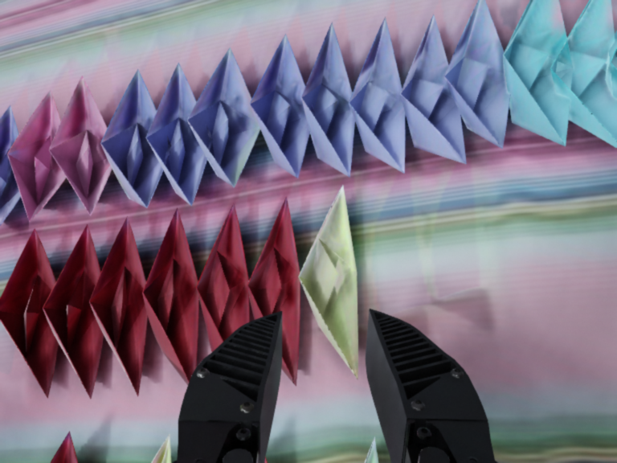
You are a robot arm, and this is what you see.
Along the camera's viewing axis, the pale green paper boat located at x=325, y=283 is 23.7 centimetres out.
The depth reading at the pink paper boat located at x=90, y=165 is 28.6 centimetres.
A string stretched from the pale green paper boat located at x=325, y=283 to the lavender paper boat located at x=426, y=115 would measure 10.0 centimetres.
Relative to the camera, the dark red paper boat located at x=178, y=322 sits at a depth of 25.9 centimetres.
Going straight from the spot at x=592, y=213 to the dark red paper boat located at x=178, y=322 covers 21.4 centimetres.
